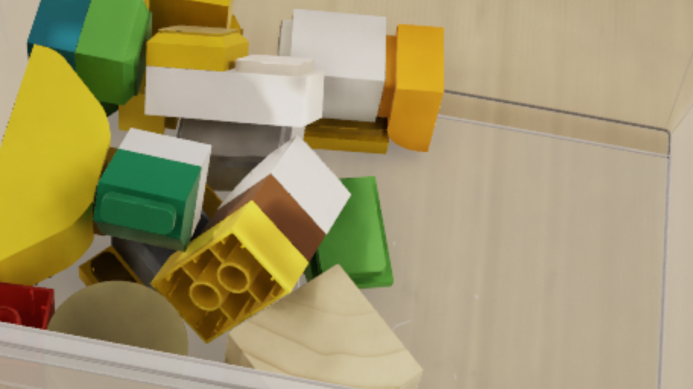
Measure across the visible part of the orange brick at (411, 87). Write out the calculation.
Actual span ~ 2.4 cm
Edge pixels: (384, 84), (443, 91)
Apparent span = sqrt((443 - 384)**2 + (91 - 84)**2) = 59 px
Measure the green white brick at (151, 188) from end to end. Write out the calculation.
Actual span ~ 4.3 cm
Edge pixels: (139, 243), (163, 135)
Apparent span = sqrt((163 - 139)**2 + (243 - 135)**2) = 111 px
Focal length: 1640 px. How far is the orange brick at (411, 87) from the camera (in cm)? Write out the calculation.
Distance = focal length * actual span / apparent span = 1640 * 2.4 / 59 = 66.7 cm
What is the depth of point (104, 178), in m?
0.58
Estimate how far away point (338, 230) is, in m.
0.65
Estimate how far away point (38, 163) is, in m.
0.61
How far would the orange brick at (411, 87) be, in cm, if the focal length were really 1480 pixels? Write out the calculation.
Distance = focal length * actual span / apparent span = 1480 * 2.4 / 59 = 60.2 cm
